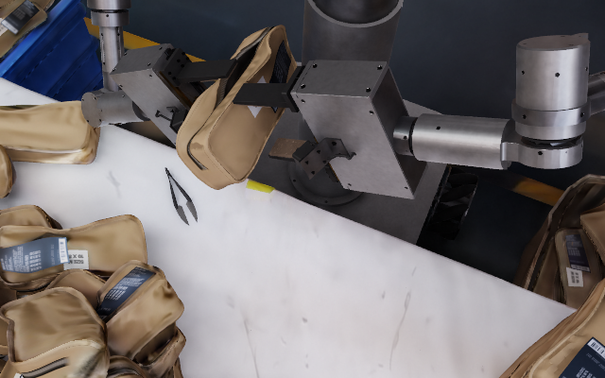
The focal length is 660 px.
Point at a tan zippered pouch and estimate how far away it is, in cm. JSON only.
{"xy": [206, 137], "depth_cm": 66.4}
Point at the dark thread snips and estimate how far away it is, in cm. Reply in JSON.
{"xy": [189, 204], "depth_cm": 98.0}
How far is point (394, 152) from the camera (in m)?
0.61
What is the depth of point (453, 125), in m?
0.57
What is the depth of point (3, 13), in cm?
149.5
